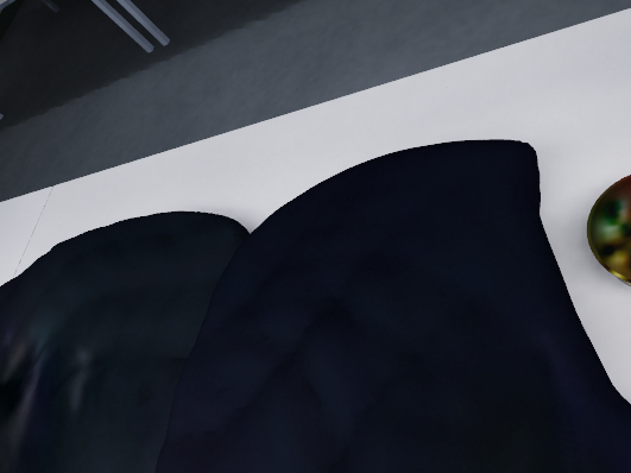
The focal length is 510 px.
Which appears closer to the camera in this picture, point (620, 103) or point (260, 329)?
point (260, 329)

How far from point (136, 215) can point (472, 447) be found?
1097mm

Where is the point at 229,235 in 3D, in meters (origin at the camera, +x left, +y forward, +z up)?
(0.160, 0.993, 0.000)

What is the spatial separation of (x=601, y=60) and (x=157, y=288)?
89.2 cm

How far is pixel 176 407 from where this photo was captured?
0.743 meters

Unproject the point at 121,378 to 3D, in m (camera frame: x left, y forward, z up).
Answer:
(0.345, 0.946, -0.255)

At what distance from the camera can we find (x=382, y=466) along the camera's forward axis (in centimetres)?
45.4

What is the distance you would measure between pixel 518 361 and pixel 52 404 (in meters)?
0.898

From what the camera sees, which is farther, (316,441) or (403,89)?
(403,89)

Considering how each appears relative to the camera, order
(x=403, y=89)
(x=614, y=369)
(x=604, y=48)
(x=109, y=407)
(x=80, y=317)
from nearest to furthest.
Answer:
(x=614, y=369), (x=604, y=48), (x=109, y=407), (x=403, y=89), (x=80, y=317)

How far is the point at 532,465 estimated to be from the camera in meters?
0.437

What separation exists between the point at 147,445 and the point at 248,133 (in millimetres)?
711

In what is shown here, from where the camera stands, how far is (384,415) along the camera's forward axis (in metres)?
0.493

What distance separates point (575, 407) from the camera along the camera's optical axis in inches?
18.55

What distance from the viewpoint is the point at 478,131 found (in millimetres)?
872

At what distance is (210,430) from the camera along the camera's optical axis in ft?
2.174

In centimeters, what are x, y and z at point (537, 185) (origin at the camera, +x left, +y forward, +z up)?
(-30.7, 69.1, 7.0)

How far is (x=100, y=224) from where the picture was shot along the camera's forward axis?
142.0 centimetres

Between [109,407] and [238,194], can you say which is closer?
[109,407]

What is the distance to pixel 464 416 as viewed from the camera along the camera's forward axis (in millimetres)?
473

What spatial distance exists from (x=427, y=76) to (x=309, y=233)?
17.68 inches

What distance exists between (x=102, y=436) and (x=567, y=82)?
0.969 metres

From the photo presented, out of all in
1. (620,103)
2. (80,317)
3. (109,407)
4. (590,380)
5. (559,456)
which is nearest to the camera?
(559,456)
